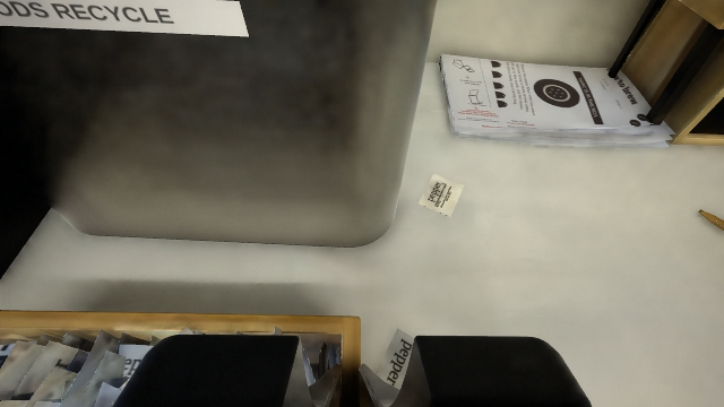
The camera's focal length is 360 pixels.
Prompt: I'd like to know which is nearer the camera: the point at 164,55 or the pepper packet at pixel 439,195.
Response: Closer: the point at 164,55

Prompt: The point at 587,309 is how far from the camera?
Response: It's about 23.0 centimeters away.

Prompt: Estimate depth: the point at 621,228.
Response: The depth is 27.1 centimeters.

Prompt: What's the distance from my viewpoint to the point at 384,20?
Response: Depth: 12.8 centimeters.

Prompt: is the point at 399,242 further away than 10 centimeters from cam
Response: yes

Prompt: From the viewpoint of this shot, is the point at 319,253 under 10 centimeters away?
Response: no

